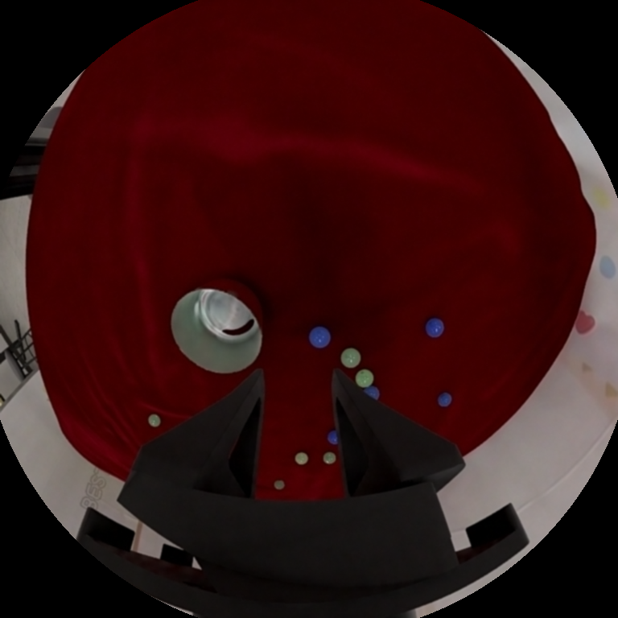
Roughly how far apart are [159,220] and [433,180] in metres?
0.174

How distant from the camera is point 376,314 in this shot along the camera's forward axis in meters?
0.147

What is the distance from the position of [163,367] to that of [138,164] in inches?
6.20

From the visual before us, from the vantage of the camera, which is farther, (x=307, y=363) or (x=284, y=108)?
(x=307, y=363)

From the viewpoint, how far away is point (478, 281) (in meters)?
0.139

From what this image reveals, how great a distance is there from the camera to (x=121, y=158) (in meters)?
0.090

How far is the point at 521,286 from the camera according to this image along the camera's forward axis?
143 mm

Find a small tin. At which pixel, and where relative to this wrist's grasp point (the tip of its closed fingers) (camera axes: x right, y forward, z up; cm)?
[196,314], offset (-6.8, 2.2, 3.3)

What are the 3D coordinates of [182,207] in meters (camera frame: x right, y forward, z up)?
(-0.076, 0.112, 0.061)

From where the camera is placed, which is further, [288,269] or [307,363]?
[307,363]

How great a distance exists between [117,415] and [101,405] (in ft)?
0.092

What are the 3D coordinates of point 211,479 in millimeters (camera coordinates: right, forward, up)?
(-23, 39, -41)

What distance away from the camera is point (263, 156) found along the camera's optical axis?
0.103 metres

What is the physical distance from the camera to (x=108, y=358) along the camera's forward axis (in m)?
0.156

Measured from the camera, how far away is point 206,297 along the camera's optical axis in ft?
0.446

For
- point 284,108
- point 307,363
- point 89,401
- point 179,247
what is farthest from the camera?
point 89,401

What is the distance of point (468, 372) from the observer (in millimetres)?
179

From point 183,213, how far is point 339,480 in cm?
35.8
